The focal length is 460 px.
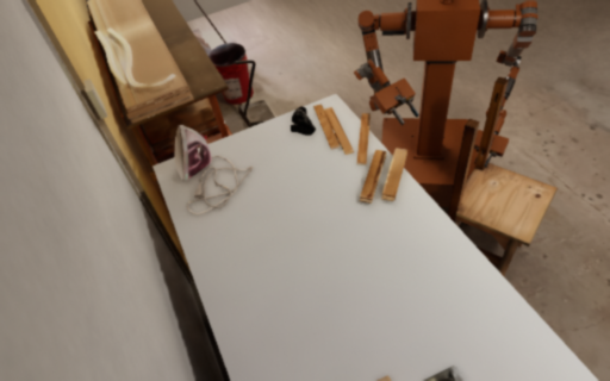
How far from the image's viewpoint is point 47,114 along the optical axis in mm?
1090

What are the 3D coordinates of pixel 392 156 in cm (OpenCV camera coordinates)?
(36.4, -14.1, 191.7)

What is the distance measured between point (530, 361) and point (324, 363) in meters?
0.593

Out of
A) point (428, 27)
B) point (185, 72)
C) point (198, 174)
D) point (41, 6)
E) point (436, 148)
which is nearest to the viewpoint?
point (41, 6)

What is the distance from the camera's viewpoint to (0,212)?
2.028ft

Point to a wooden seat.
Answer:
(496, 213)

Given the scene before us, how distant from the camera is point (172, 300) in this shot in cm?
173.8

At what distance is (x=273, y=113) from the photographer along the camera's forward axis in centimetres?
356.0

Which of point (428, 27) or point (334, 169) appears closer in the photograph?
point (334, 169)

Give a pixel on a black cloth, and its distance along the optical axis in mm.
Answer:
(305,122), 2091 mm

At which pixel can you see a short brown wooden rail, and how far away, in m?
(374,174), 1.825 m

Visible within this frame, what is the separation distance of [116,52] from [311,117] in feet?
3.572

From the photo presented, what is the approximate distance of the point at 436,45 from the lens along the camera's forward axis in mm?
2168

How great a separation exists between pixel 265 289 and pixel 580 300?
5.619 ft

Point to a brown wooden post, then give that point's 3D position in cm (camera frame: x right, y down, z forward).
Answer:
(487, 133), at (85.8, -26.6, 216.7)

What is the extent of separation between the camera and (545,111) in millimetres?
3225

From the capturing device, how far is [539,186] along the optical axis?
7.313 feet

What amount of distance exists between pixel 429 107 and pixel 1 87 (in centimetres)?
203.8

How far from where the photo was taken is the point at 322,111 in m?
2.140

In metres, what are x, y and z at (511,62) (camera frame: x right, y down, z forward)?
(1.080, -0.669, 2.413)

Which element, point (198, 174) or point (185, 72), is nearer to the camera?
point (198, 174)
